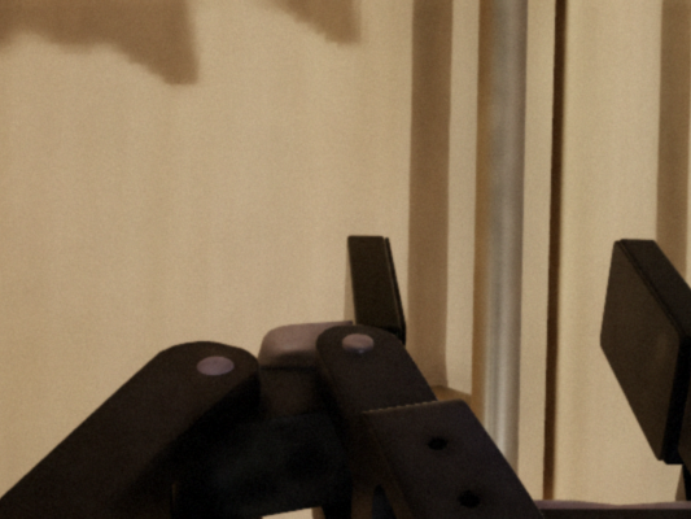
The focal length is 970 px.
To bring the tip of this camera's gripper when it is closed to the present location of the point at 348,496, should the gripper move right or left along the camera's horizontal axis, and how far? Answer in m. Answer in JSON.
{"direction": "left", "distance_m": 0.026}

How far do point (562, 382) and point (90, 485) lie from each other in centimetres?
21.1

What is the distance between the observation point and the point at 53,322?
22.7cm

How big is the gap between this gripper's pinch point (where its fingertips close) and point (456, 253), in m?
0.098

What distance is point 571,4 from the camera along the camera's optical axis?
284 mm

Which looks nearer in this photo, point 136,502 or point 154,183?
point 136,502

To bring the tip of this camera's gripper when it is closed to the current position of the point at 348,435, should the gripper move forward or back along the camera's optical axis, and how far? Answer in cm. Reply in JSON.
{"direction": "back", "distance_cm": 6.3}

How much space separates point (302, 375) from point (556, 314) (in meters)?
0.172

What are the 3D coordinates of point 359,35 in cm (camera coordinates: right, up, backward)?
(0.4, 5.9, -25.7)

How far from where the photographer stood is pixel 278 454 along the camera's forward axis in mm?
121

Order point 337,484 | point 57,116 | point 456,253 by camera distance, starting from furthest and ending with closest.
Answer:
point 456,253 > point 57,116 > point 337,484

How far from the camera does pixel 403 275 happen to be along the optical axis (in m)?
0.264

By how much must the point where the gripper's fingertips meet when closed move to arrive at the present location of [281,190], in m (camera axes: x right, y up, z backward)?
(-0.043, 0.022, -0.076)

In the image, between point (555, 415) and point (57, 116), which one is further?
point (555, 415)

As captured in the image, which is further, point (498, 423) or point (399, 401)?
point (498, 423)

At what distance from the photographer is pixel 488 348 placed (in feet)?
0.775

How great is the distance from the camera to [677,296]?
14.7 centimetres

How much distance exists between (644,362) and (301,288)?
0.384ft

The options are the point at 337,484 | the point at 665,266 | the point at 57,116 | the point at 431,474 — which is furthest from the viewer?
the point at 57,116

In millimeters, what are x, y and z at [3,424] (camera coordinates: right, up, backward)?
(-79, -38, -223)

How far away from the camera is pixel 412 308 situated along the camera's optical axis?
265 millimetres

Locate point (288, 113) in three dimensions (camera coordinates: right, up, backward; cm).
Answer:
(-1.5, 3.7, -24.9)

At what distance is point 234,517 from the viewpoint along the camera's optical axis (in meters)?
0.122

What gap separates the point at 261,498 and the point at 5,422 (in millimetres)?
122

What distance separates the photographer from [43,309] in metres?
0.226

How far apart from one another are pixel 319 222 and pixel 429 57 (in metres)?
0.056
